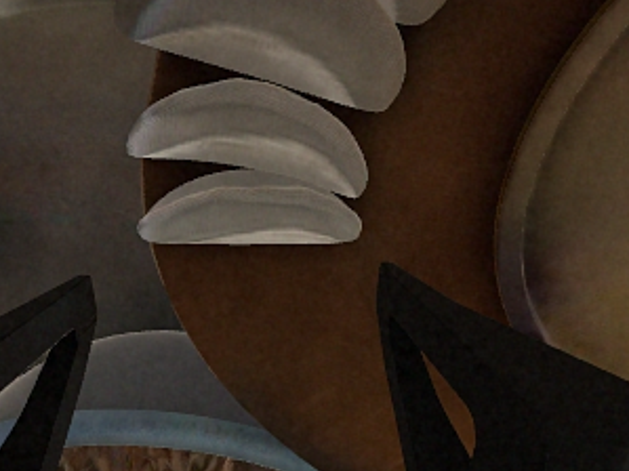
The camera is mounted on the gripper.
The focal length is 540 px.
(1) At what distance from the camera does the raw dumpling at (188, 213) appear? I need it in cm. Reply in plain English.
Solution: The distance from the camera to the raw dumpling at (188, 213) is 14.5 centimeters.
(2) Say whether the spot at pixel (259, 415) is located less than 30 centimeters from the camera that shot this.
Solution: Yep.
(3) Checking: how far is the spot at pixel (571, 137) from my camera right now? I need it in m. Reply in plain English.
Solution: The distance between the lens and the spot at pixel (571, 137) is 0.156 meters.
